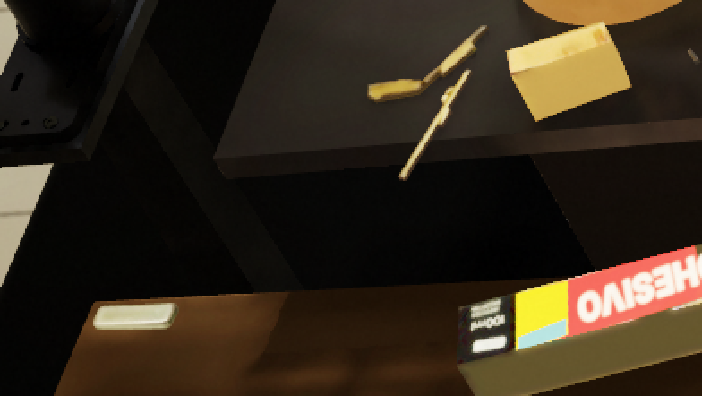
1. What is the true length of the wooden block, not its size in pixels? In m, please. Digits only.
0.06
2. To grasp the wooden block, what opening width is needed? In m, please. Digits only.
0.04
3. depth from camera for the wooden block
In m, please. Digits only.
2.76
4. Depth of the colourful package from the viewer? In m, please. Digits only.
2.74
5. how far away is the bent wooden strip at (457,58) from the camera in this shot
In m, please. Digits only.
2.85
